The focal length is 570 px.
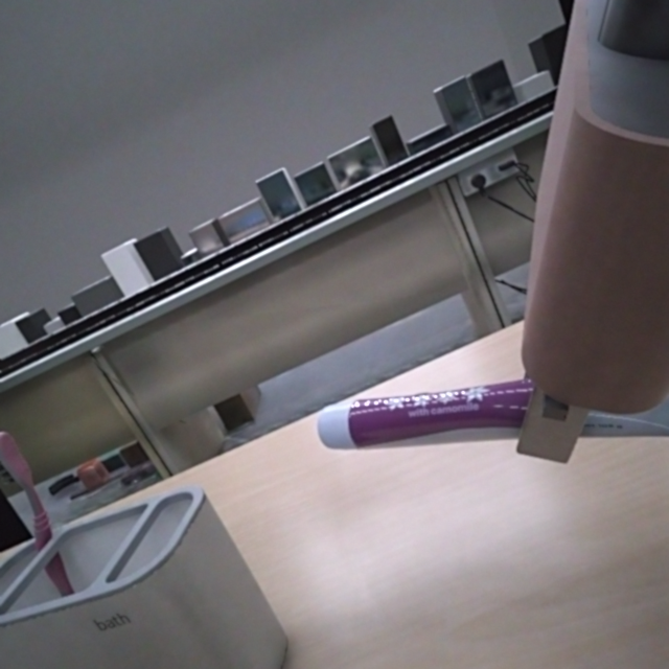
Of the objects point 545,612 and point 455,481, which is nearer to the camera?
point 545,612

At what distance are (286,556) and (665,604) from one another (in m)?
0.250

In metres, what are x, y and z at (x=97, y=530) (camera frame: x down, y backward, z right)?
(0.123, -0.357, -0.148)

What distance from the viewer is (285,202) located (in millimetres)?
1718

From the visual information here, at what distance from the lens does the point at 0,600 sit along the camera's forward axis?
307mm

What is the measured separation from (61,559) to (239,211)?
1.462 m

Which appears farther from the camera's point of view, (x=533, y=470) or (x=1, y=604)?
(x=533, y=470)

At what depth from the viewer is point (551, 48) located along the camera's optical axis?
5.299 ft

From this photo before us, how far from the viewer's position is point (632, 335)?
0.146 meters

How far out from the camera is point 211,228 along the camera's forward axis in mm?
1717

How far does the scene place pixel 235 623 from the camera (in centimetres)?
30.0

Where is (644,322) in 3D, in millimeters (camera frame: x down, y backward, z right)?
(-3, -142, 77)

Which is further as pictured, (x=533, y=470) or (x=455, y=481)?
(x=455, y=481)

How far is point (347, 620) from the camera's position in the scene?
0.339 meters

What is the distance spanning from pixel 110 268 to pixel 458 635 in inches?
66.43

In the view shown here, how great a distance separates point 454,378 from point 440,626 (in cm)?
28.4

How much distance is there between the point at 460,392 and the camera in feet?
0.932
